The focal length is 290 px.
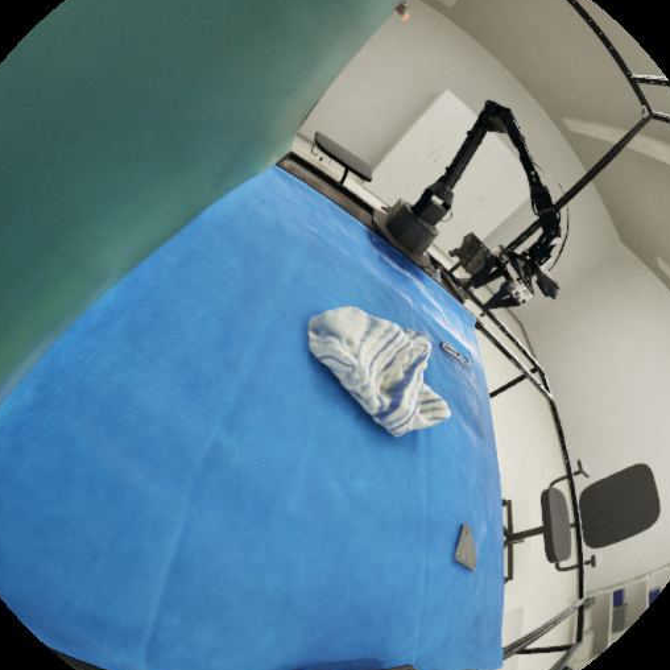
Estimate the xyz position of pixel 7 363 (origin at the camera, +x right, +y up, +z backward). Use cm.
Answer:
(-25.4, -2.4, -12.1)

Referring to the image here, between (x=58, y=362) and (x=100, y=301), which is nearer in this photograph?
(x=58, y=362)

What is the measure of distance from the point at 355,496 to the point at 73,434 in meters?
0.287

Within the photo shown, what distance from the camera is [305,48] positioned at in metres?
0.291

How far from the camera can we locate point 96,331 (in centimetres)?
21.6

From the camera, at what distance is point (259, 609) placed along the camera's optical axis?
165 mm

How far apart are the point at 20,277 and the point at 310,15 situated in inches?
17.27

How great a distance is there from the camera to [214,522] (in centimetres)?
19.6

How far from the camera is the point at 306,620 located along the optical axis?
6.95 inches

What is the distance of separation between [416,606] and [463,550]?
119mm

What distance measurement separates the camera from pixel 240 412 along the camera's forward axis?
272 mm

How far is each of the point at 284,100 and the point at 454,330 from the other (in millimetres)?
647

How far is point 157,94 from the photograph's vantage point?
14.9 cm

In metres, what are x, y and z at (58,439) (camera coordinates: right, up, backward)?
(-0.222, -0.086, -0.149)

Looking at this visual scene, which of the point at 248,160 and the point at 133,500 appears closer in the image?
the point at 133,500

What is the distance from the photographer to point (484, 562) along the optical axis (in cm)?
32.9

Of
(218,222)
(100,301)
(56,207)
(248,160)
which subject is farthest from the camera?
(248,160)
